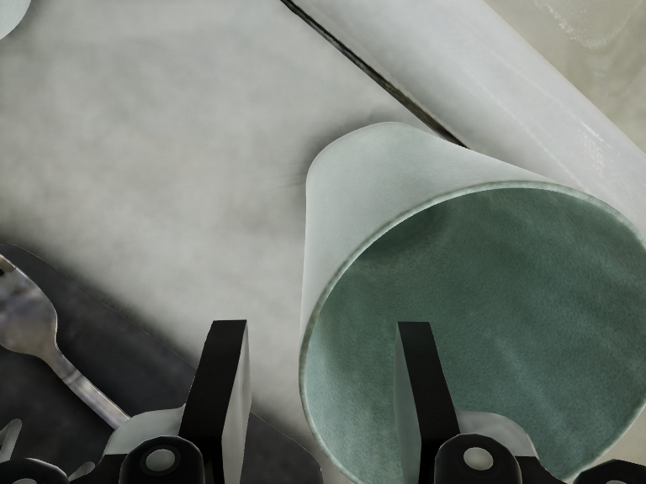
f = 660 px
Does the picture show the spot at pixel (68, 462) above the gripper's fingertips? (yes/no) no
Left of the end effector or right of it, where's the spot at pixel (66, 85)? left
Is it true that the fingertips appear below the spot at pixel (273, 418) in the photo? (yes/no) no
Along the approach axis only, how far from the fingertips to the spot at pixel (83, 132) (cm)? about 12.2 cm
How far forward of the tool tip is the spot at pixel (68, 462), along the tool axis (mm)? about 94 mm
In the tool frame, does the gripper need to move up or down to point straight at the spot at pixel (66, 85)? up
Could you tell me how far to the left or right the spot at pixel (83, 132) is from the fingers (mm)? left 88 mm
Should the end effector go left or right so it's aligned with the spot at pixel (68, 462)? left
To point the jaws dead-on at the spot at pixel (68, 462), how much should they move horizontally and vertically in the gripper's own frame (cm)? left 10.6 cm / down 11.7 cm
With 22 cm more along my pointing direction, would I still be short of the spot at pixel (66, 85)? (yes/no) no
